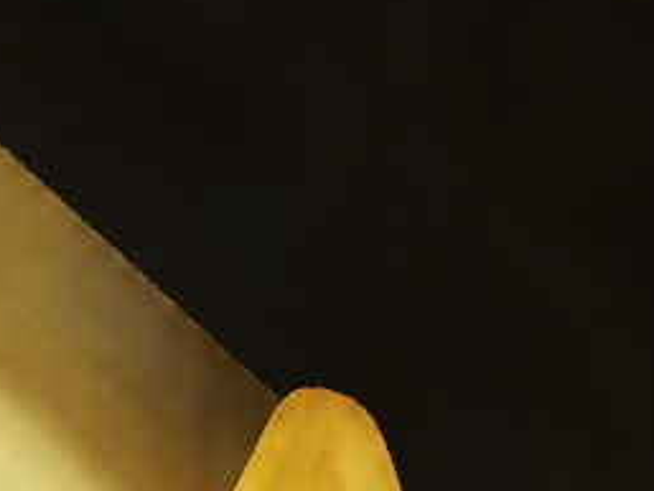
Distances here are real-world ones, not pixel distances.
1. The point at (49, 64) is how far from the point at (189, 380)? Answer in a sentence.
A straight line from the point at (189, 380) to the point at (49, 64) would be 2.8 inches long.
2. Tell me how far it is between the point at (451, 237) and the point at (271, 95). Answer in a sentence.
distance from the point at (451, 237) to the point at (271, 95) is roughly 1.5 inches
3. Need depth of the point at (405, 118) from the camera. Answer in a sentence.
The point at (405, 118) lies at roughly 5.5 inches from the camera.
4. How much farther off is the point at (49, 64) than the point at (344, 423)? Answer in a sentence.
The point at (49, 64) sits deeper in the scene than the point at (344, 423), by 3.2 inches.
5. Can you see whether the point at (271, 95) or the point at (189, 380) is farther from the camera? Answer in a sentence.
Out of the point at (271, 95) and the point at (189, 380), the one further from the camera is the point at (189, 380).
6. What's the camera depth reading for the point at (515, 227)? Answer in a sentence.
Seen from the camera, the point at (515, 227) lies at a depth of 5.5 inches.
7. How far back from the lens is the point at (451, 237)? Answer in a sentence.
The distance between the lens and the point at (451, 237) is 5.8 inches.
